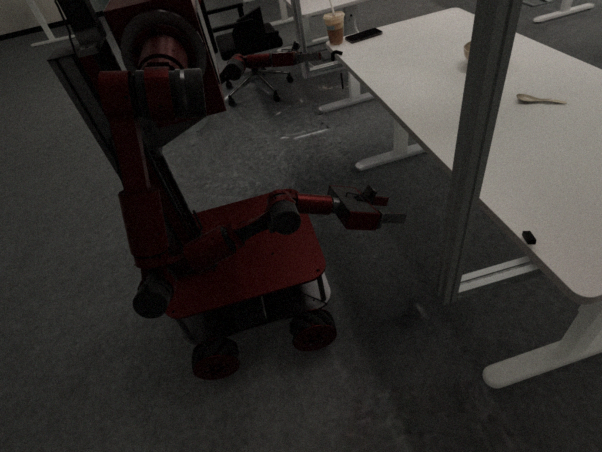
Relative to the camera, the iced coffee cup @ (334, 39) sits at a depth of 1.80m.
In the real scene, the iced coffee cup @ (334, 39) and point (220, 368) are separated by 1.53m, point to point.
The distance from the camera to point (121, 148) is 0.68m.
The distance between the lens and point (220, 368) is 1.41m.
distance from the phone @ (374, 33) to point (572, 292) is roughly 1.52m
Along the camera's viewing axis, point (572, 292) is 0.74m out.
